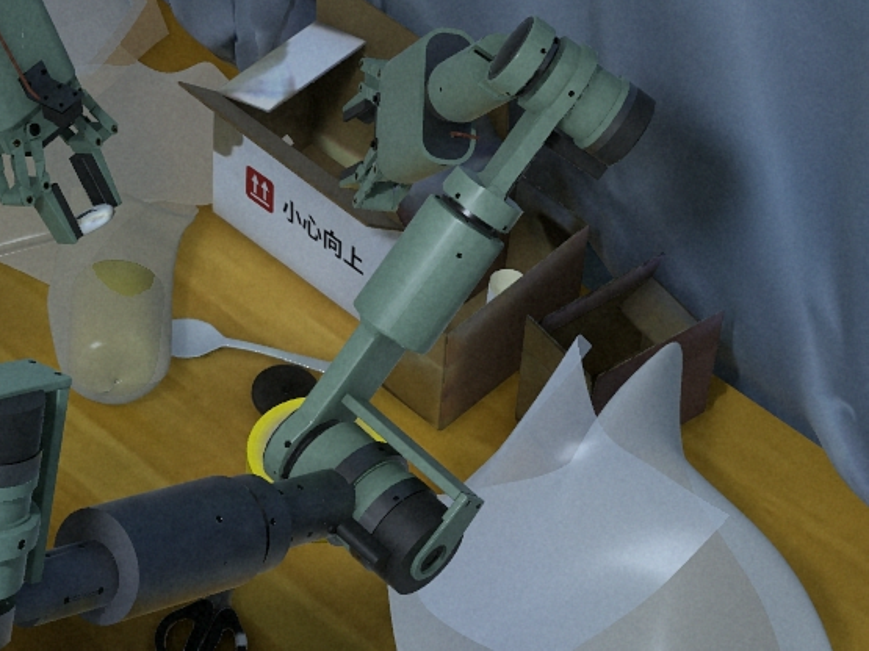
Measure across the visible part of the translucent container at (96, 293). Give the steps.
Actual size ≈ 10.4 cm
Opposite edges: (50, 285), (172, 308)
Size in the image = √((172 - 50)² + (308 - 285)²) = 124 px
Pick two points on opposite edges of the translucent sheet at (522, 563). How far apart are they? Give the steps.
Actual size ≈ 18.5 cm
Opposite edges: (458, 631), (628, 452)
Size in the image = √((628 - 458)² + (631 - 452)²) = 247 px
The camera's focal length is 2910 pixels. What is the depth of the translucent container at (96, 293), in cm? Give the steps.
Depth = focal length · actual size / size in the image = 2910 · 10.4 / 124 = 244.1 cm
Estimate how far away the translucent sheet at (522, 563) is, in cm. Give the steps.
Depth = focal length · actual size / size in the image = 2910 · 18.5 / 247 = 218.0 cm
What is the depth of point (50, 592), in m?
1.728
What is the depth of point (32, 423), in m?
1.635
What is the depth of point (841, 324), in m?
2.193
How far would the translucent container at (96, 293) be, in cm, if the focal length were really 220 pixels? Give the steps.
Depth = focal length · actual size / size in the image = 220 · 10.4 / 124 = 18.5 cm
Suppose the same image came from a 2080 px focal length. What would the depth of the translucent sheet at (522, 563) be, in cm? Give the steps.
Depth = focal length · actual size / size in the image = 2080 · 18.5 / 247 = 155.8 cm
